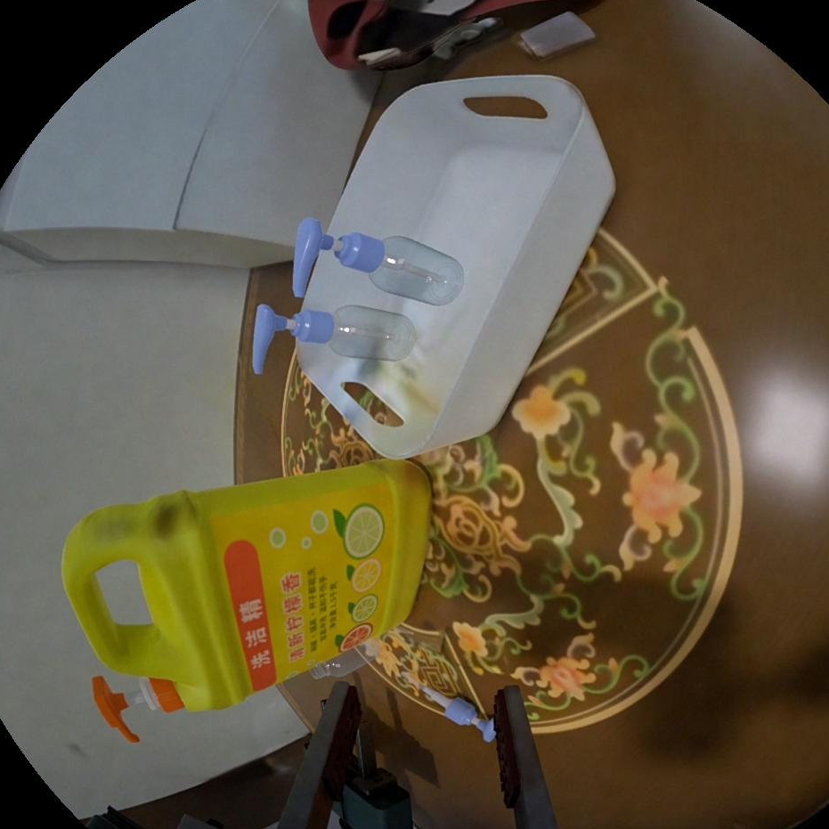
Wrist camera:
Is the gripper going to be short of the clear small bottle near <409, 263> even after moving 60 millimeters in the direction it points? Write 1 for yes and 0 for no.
1
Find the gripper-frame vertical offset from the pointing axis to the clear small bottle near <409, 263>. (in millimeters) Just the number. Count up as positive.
174
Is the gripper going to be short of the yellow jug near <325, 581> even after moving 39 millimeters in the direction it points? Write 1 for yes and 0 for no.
1
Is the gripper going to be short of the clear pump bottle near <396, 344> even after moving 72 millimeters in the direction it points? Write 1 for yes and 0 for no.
1
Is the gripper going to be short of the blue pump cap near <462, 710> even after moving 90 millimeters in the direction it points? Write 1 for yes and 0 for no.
1
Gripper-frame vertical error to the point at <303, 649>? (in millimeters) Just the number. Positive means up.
-47
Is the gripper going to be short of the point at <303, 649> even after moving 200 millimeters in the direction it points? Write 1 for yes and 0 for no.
0
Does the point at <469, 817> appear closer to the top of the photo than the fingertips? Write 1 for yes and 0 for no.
0
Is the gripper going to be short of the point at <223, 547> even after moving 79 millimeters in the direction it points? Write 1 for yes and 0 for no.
0
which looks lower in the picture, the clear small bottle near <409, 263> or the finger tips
the finger tips
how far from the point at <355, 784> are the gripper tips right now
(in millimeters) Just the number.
281
